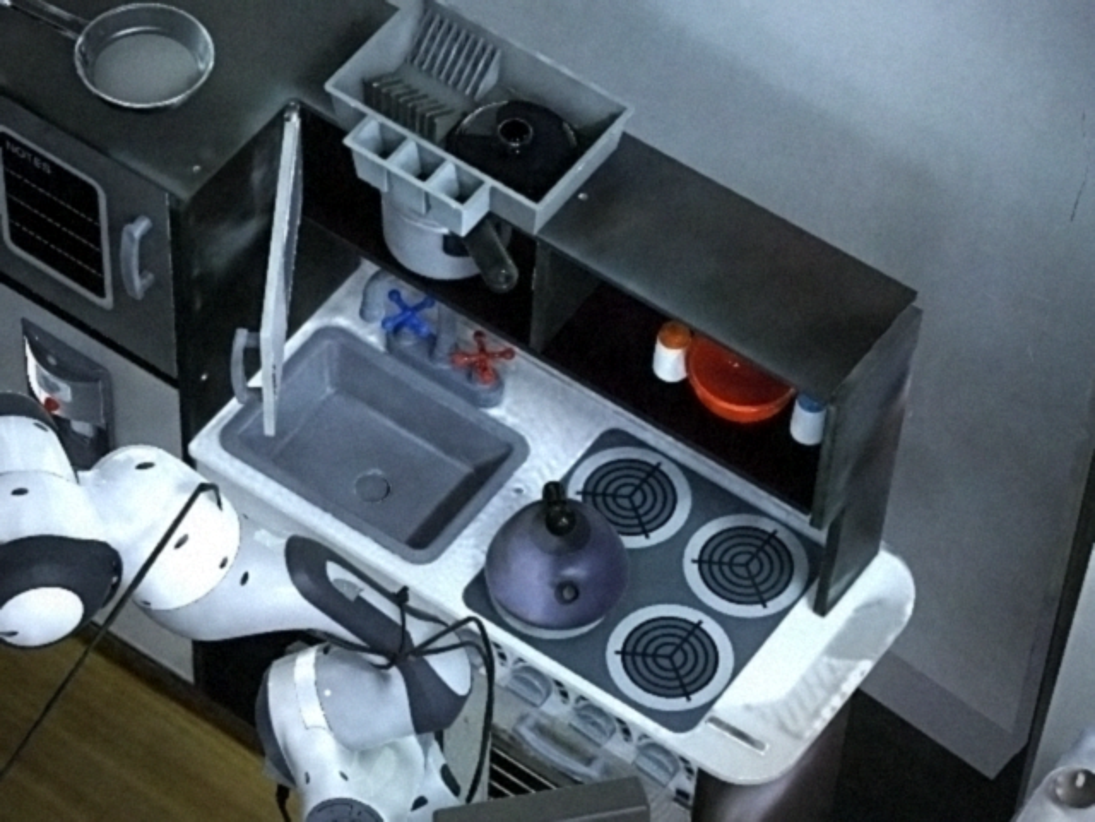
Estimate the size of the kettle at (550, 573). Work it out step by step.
Actual size ≈ 12.4 cm
Endpoints: (510, 614), (606, 518)
Apparent size = √((606 − 510)² + (614 − 518)²) = 136 px
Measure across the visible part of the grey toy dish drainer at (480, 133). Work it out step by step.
Actual size ≈ 23.9 cm
Endpoints: (349, 59), (577, 188)
Apparent size = √((577 − 349)² + (188 − 59)²) = 262 px
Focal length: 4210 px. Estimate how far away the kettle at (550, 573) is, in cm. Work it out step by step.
Depth = focal length × actual size ÷ apparent size = 4210 × 12.4 ÷ 136 = 383.9 cm
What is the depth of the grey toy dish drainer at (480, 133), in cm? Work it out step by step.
Depth = focal length × actual size ÷ apparent size = 4210 × 23.9 ÷ 262 = 384.0 cm
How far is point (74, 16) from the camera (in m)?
3.800
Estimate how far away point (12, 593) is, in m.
3.183
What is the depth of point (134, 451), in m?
3.291
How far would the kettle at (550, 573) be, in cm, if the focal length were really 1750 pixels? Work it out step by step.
Depth = focal length × actual size ÷ apparent size = 1750 × 12.4 ÷ 136 = 159.6 cm
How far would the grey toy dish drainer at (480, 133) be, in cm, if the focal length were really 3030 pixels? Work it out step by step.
Depth = focal length × actual size ÷ apparent size = 3030 × 23.9 ÷ 262 = 276.4 cm
